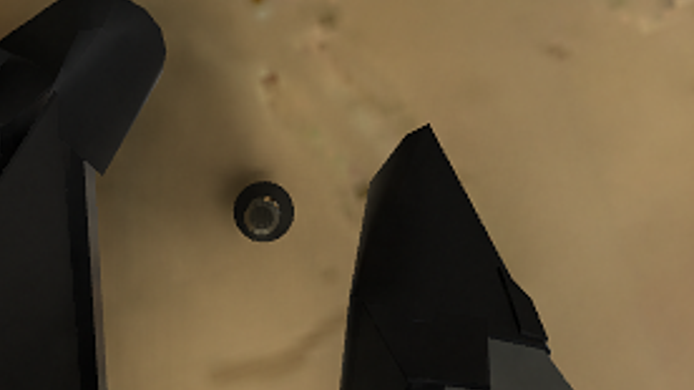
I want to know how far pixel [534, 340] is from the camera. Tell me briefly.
The camera is 109 mm from pixel [534, 340].
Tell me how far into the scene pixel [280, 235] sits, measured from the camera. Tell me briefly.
152 mm or so.
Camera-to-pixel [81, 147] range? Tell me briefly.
Estimated at 99 mm.
